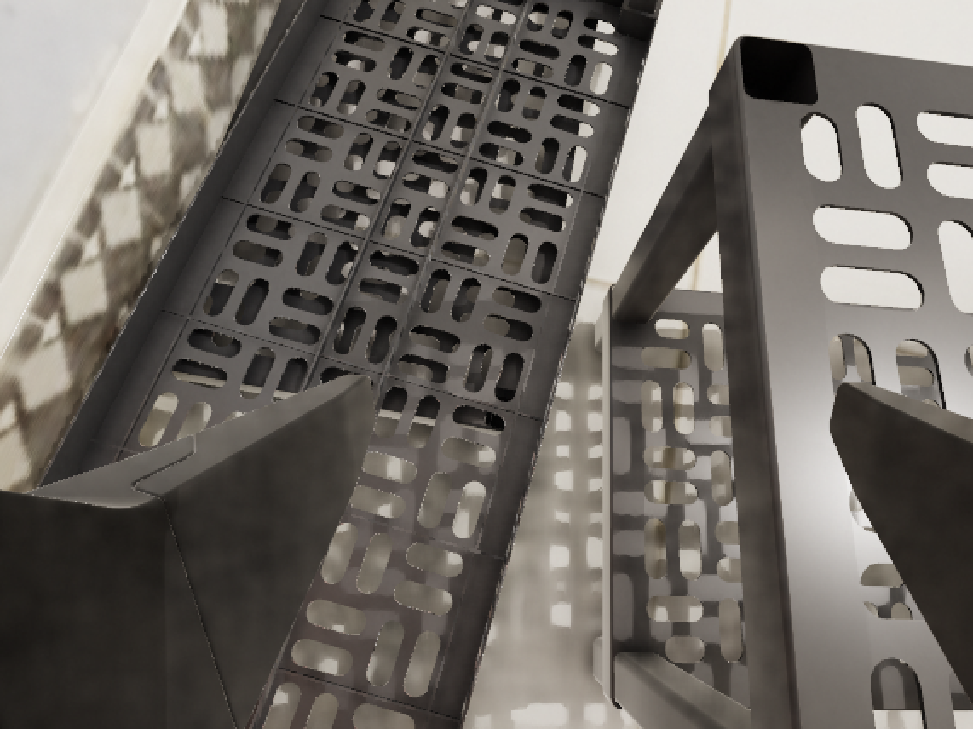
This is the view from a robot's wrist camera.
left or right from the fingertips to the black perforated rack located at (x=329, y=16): Left.
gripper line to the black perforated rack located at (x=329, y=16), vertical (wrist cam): 4.1 inches up.
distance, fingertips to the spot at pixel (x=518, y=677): 10.7 inches.
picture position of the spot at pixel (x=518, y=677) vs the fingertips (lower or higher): Lower.
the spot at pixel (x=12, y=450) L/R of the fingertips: Left.
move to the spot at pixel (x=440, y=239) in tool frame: 3.2 inches to the left, 0.9 inches down, 9.8 inches forward.
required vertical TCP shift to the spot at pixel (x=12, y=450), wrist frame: 3.8 inches down.
